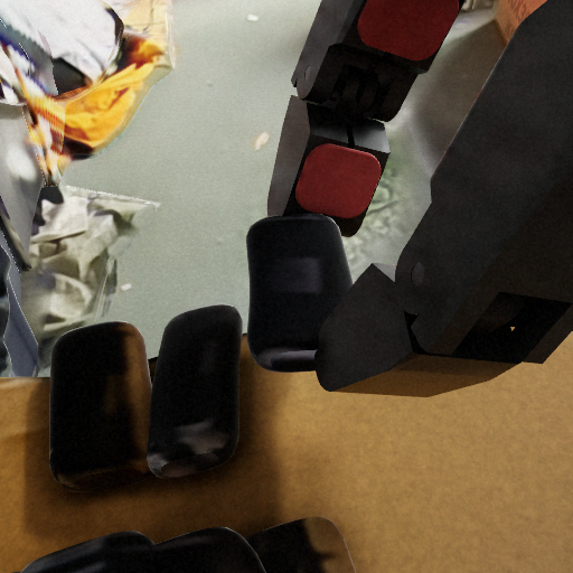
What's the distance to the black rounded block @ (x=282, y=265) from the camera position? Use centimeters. 23.1 cm
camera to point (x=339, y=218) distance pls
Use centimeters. 25.9 cm
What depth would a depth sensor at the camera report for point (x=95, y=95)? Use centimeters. 108.0 cm
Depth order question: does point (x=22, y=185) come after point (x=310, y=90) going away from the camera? yes
